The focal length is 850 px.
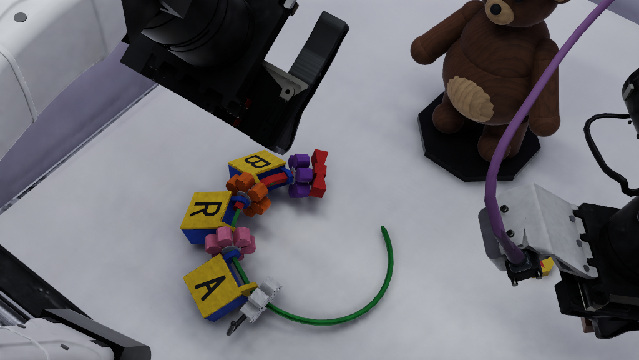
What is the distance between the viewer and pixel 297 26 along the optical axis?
1.014 m

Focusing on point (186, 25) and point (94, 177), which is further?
point (94, 177)

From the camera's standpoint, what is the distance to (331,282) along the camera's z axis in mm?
798

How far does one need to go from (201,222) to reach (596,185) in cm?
41.2

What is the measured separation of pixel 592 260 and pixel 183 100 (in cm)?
50.1

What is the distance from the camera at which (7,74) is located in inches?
14.03

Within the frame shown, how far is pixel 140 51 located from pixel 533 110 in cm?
37.4

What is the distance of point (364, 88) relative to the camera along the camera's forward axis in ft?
3.136

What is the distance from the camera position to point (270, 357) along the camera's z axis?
29.46 inches

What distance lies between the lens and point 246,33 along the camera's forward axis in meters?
0.557

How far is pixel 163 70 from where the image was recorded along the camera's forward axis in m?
0.591

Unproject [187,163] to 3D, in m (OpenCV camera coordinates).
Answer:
(-0.136, -0.017, 0.878)

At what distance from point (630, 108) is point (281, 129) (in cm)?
24.1

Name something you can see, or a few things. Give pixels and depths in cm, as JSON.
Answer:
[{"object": "lei", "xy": [212, 284], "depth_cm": 74.9}]

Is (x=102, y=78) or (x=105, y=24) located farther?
(x=102, y=78)

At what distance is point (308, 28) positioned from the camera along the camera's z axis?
39.86 inches

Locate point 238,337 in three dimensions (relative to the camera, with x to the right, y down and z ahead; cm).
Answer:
(-7.2, 14.0, 75.9)

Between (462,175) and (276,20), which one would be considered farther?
(462,175)
